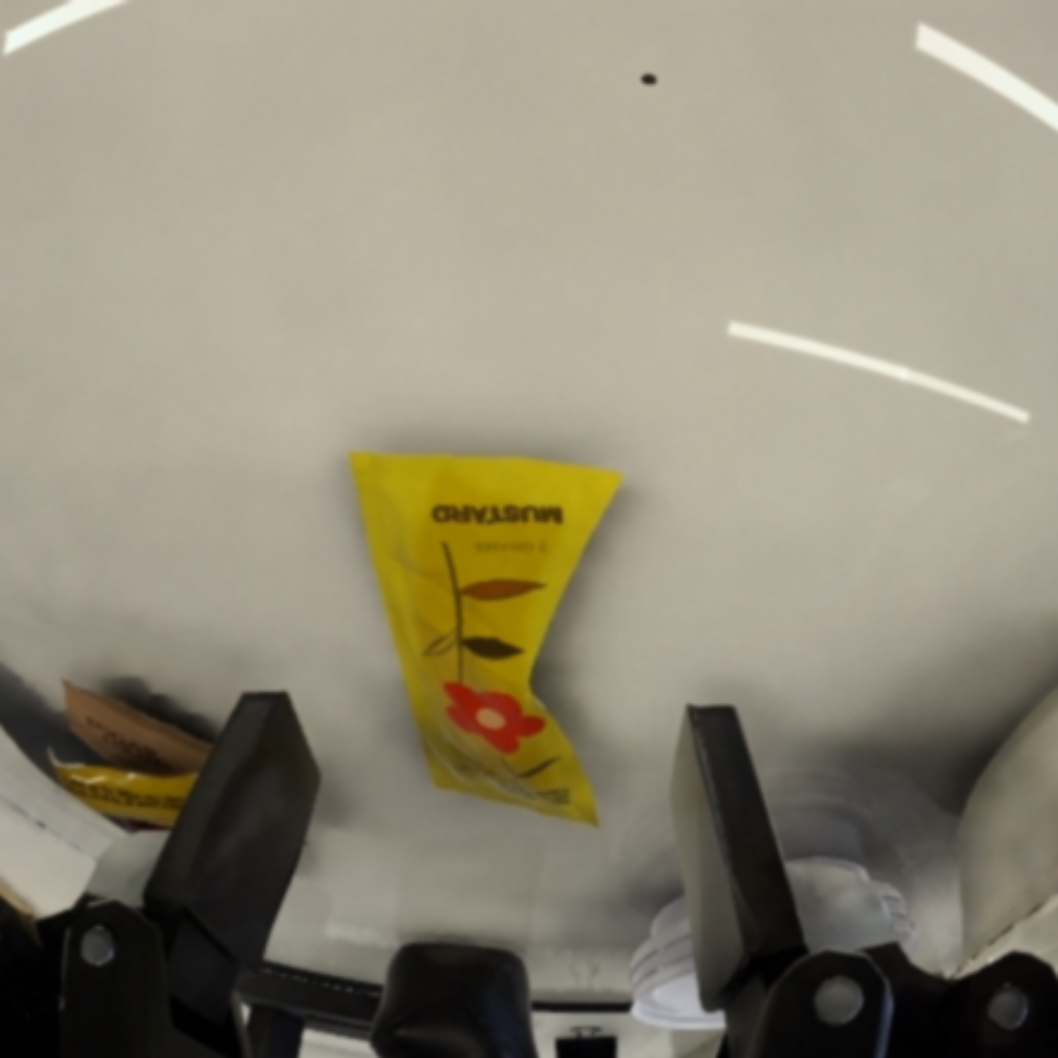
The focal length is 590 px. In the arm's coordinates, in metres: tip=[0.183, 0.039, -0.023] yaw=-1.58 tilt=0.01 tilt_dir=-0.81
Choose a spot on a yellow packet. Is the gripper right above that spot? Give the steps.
Yellow packet: at (475, 597)
Going straight down, the gripper lands at: (489, 688)
Offset right in the image ≈ -0.002 m
Offset up in the image ≈ 0.015 m
Image right, in the arm's axes = (cos(yaw), sin(yaw)) = (cos(-1.58), sin(-1.58)) = (-0.009, -1.000)
Image up, in the arm's axes = (-sin(yaw), cos(yaw)) = (1.000, -0.009)
Move = offset right × image right + offset up × image up = -0.002 × (-0.009, -1.000) + 0.015 × (1.000, -0.009) = (0.015, 0.002) m
Goal = tip + move = (0.183, 0.039) + (0.015, 0.002) = (0.198, 0.041) m
Length of the move = √(0.015² + 0.002²) = 0.015 m
Lined up (within 0.02 m)? 0.015 < 0.02, so yes
